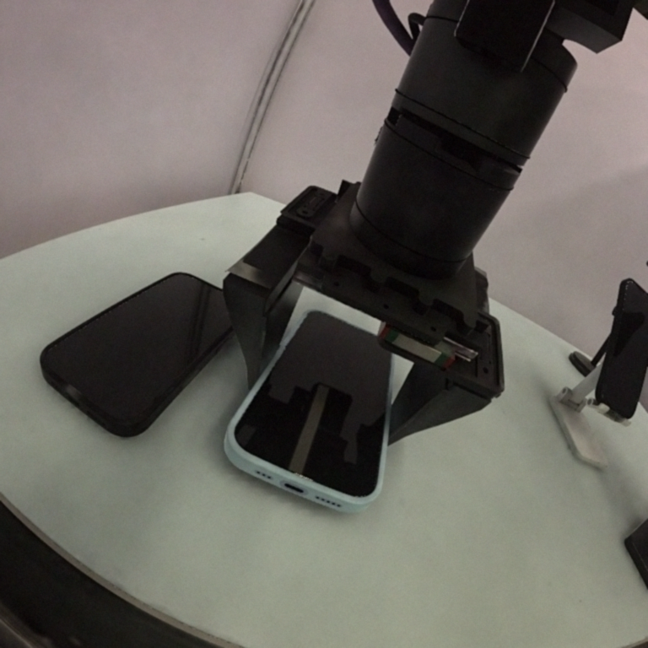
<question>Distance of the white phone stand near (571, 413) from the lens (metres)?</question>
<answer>0.321 metres</answer>
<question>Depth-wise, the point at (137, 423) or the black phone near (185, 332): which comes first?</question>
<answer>the point at (137, 423)</answer>
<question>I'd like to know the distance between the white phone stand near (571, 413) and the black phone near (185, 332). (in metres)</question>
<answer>0.428 metres</answer>
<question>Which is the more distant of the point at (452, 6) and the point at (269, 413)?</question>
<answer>the point at (269, 413)</answer>
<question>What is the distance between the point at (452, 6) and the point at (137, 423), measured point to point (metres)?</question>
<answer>0.201 metres</answer>
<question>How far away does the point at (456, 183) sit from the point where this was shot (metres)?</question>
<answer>0.097 metres</answer>
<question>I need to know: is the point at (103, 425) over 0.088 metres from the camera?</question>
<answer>yes</answer>
